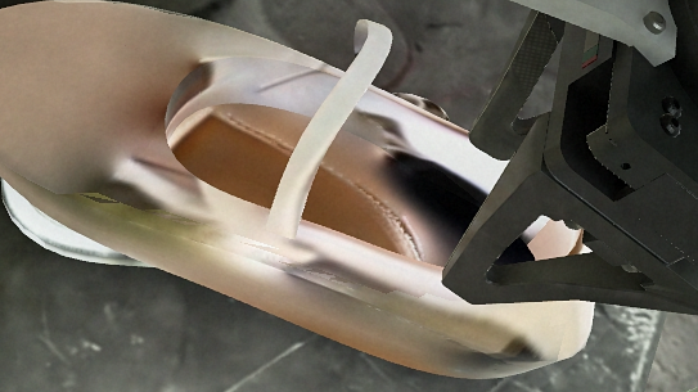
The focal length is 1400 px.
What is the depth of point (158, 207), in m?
0.480
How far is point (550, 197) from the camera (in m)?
0.342
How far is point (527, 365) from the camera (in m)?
0.499
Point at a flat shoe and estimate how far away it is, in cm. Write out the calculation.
Position in the image: (350, 262)
Endpoints: (222, 292), (317, 60)
Apparent size = √((317 − 222)² + (292 − 60)²) = 251 px
Actual size ≈ 9.2 cm
Distance from the camera = focal length × actual size ÷ apparent size = 1400 × 9.2 ÷ 251 = 51.3 cm
